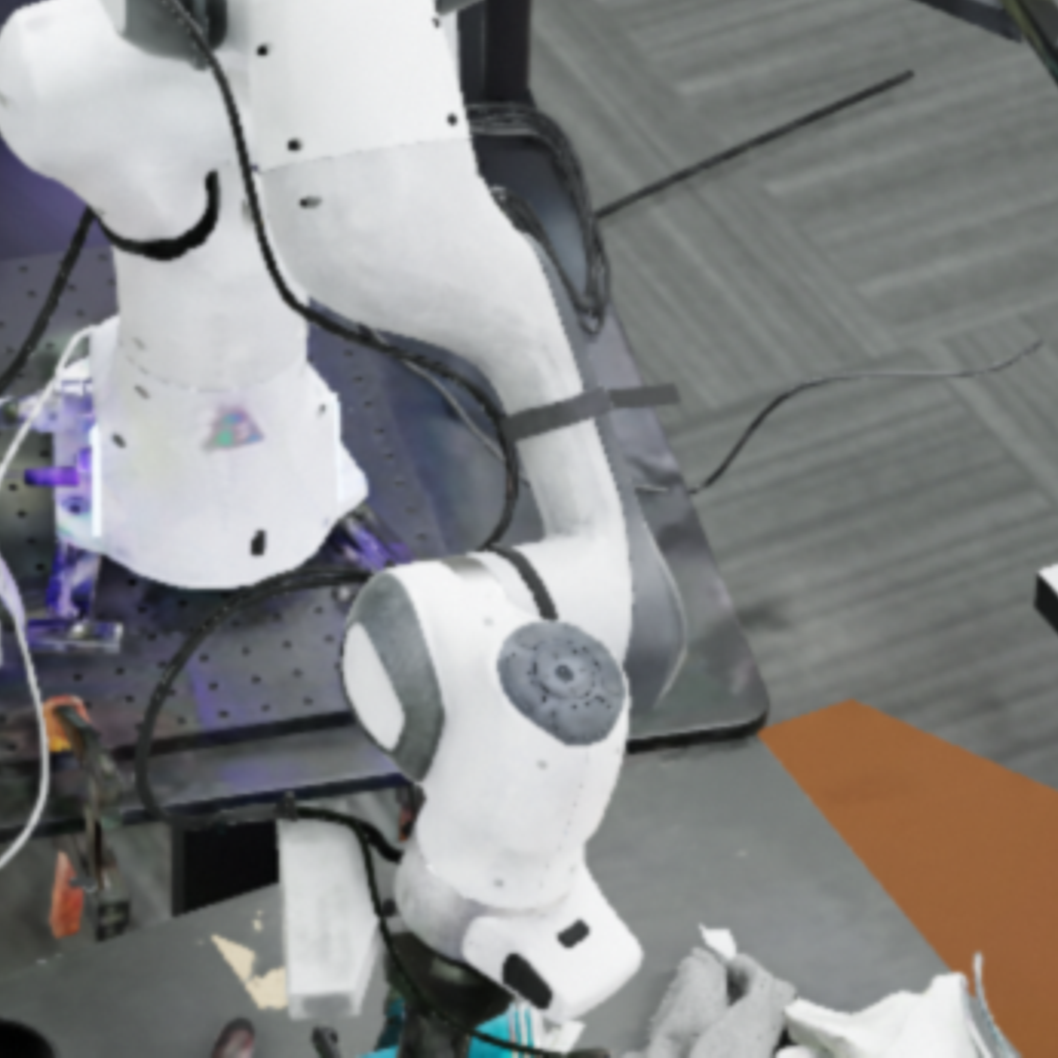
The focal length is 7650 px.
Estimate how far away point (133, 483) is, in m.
4.498
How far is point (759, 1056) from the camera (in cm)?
424.2
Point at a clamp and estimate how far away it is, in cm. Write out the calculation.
Position in the image: (65, 921)
Edge pixels: (84, 708), (91, 928)
Apparent size = √((91 - 84)² + (928 - 708)²) = 220 px
Physical size ≈ 13.0 cm
Depth = focal length · physical size / apparent size = 7650 · 13.0 / 220 = 452.0 cm
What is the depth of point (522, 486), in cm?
465.6
